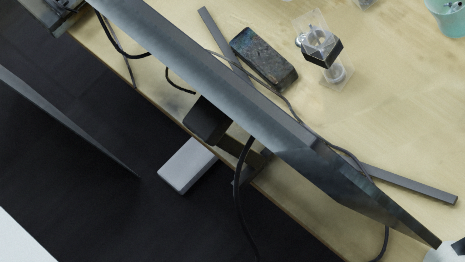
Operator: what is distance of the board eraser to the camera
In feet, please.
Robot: 8.6
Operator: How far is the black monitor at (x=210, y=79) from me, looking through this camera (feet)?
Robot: 7.0
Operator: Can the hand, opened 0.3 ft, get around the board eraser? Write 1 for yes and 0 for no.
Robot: 1
